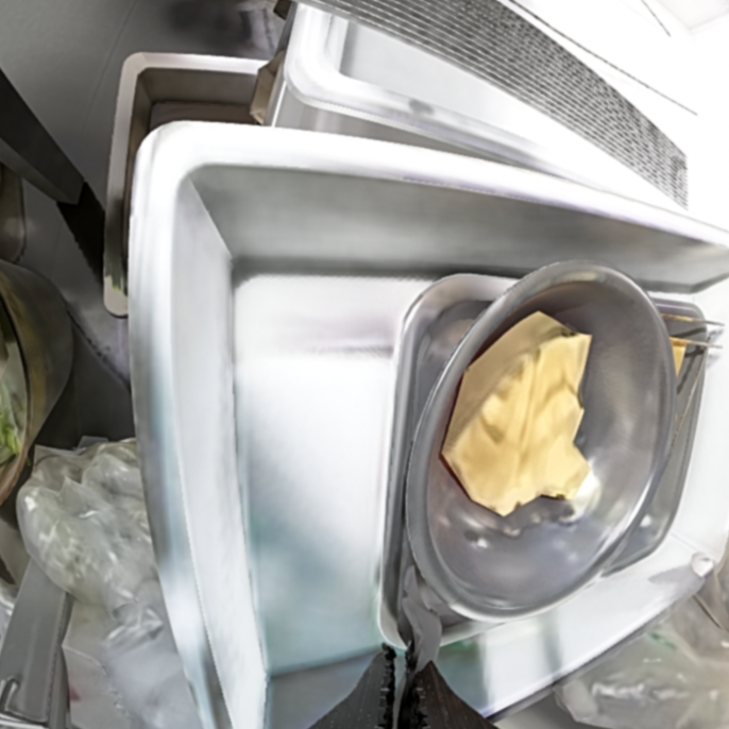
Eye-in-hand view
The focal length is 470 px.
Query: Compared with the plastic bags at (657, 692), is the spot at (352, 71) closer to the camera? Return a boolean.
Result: True
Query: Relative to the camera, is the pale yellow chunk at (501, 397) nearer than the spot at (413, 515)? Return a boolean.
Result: False
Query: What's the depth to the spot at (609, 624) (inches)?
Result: 9.9 inches.
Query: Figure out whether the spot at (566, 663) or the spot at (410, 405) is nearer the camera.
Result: The spot at (410, 405).
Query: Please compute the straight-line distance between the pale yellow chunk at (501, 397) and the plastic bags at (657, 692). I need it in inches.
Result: 9.9 inches.
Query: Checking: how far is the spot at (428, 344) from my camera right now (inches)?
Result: 8.2 inches.
